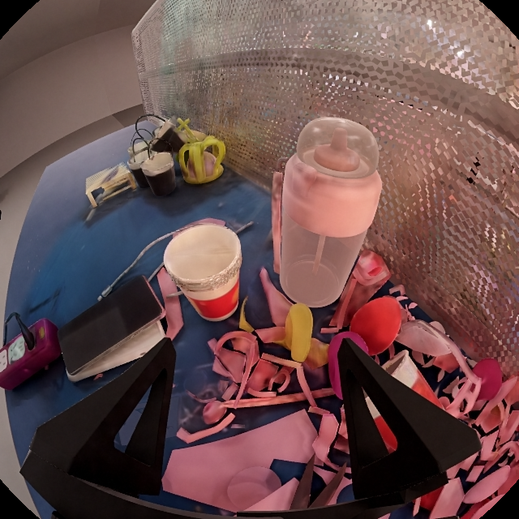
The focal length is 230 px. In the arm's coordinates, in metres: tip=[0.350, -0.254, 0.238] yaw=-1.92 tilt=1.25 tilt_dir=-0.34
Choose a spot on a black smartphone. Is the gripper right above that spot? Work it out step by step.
Black smartphone: pixel (124, 306)
Going straight down, the gripper lands at: (261, 391)
Offset right in the image ≈ -0.167 m
Offset up in the image ≈ 0.084 m
Image right, in the arm's axes = (cos(yaw), sin(yaw)) = (cos(-1.92), sin(-1.92)) = (-0.342, -0.940)
Image up, in the arm's axes = (-sin(yaw), cos(yaw)) = (0.940, -0.342)
Move = offset right · image right + offset up · image up = -0.167 · (-0.342, -0.940) + 0.084 · (0.940, -0.342) = (0.136, 0.128) m
Target = tip + move = (0.350, -0.254) + (0.136, 0.128) = (0.486, -0.126) m
Length of the move = √(0.136² + 0.128²) = 0.187 m
Lined up (within 0.02 m)? 0.187 ≥ 0.02, so no
